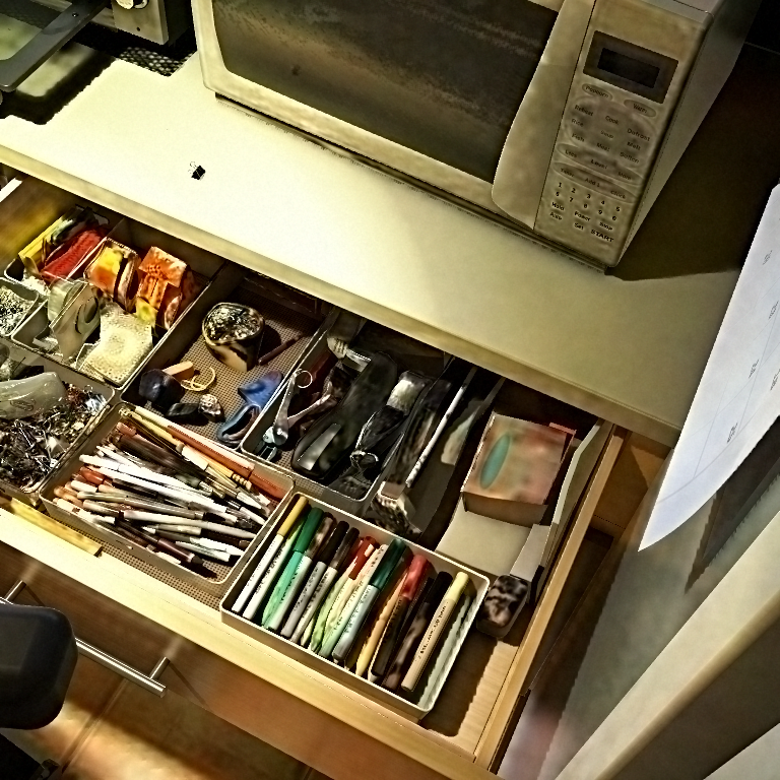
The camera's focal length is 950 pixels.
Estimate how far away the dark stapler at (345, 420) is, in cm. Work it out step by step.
Real size ≈ 16.8 cm
Endpoints: (299, 473), (395, 364)
Apparent size = √((395 - 299)² + (473 - 364)²) = 145 px
Distance = focal length · real size / apparent size = 950 · 16.8 / 145 = 110.1 cm
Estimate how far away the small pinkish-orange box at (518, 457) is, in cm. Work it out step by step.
Real size ≈ 11.1 cm
Endpoints: (495, 519), (532, 422)
Apparent size = √((532 - 495)² + (519 - 422)²) = 104 px
Distance = focal length · real size / apparent size = 950 · 11.1 / 104 = 101.4 cm
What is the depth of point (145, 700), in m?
1.628
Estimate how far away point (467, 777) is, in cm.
74.5
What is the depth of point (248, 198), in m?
1.033
